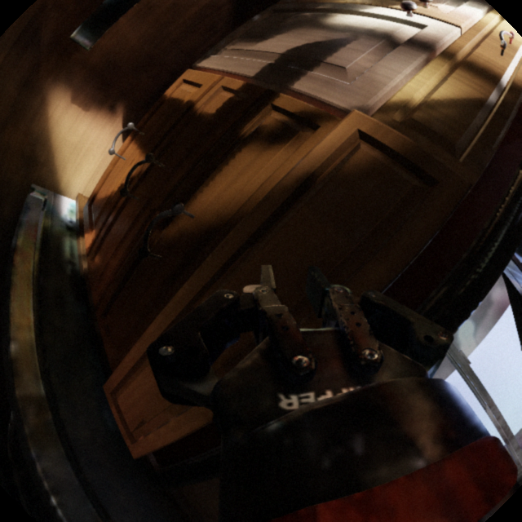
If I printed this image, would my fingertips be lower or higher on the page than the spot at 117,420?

Higher

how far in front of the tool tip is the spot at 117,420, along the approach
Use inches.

About 0.6 in

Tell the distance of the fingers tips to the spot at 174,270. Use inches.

About 7.5 in

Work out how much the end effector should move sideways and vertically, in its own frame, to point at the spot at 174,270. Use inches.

5.1 in left and 1.8 in down

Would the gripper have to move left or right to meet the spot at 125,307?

Left

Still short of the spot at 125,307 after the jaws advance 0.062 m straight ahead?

Yes

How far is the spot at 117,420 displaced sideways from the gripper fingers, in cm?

24.9 cm left

